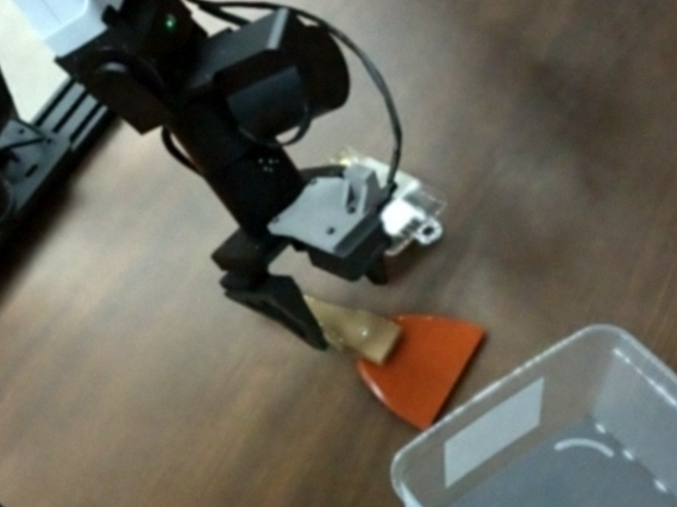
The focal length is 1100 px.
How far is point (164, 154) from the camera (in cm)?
97.8
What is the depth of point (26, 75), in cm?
215.2
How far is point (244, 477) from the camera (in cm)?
79.5
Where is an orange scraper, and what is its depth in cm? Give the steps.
Position in the image: (427, 349)
Endpoints: (316, 300), (455, 380)
Size in the image = sqrt((455 - 316)**2 + (380 - 300)**2) = 160 px
True size ~ 12.2 cm
Depth = focal length * true size / size in the image = 1100 * 12.2 / 160 = 83.9 cm
